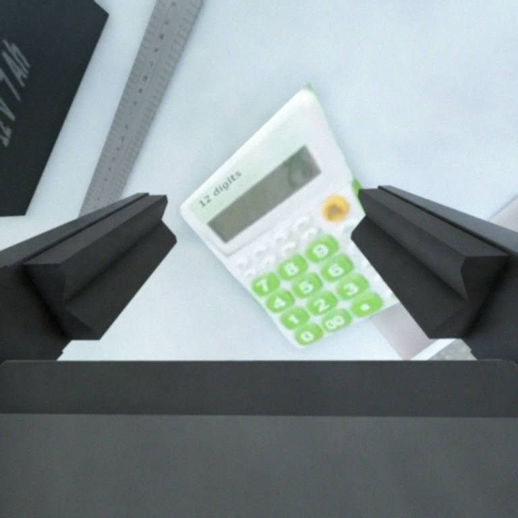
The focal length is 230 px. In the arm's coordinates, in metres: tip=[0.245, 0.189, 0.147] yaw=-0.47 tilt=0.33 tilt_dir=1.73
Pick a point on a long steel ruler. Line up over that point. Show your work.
Long steel ruler: at (135, 100)
Where the gripper would land: (279, 206)
Error right in the image ≈ -0.119 m
Error up in the image ≈ 0.086 m
Image right, in the arm's axes = (cos(yaw), sin(yaw)) = (cos(-0.47), sin(-0.47)) = (0.892, -0.453)
Image up, in the arm's axes = (-sin(yaw), cos(yaw)) = (0.453, 0.892)
Move = error right · image right + error up · image up = -0.119 · (0.892, -0.453) + 0.086 · (0.453, 0.892) = (-0.067, 0.131) m
Target = tip + move = (0.245, 0.189) + (-0.067, 0.131) = (0.178, 0.320) m
Distance to move = √((-0.067)² + 0.131²) = 0.147 m
Lined up before the move (within 0.02 m)? 0.147 ≥ 0.02, so no
